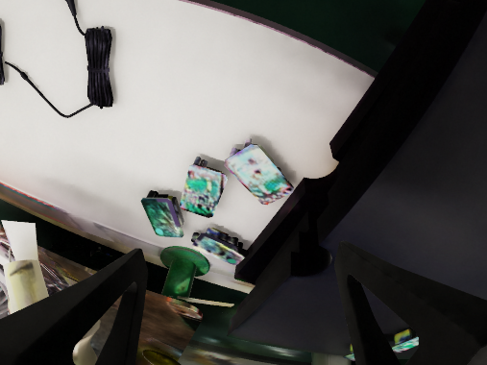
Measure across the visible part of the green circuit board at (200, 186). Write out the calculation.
True span ≈ 3.8 cm
Edge pixels: (185, 181), (221, 193)
Span in the image = √((221 - 185)² + (193 - 181)²) = 38 px
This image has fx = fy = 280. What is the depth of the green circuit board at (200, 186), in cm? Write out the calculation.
Distance = focal length · true span / span in the image = 280 · 3.8 / 38 = 28.0 cm
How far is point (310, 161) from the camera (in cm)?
26.1
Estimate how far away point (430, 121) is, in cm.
11.6
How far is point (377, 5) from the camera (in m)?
0.674
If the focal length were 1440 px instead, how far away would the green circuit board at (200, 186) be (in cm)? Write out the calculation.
Distance = focal length · true span / span in the image = 1440 · 3.8 / 38 = 144.0 cm
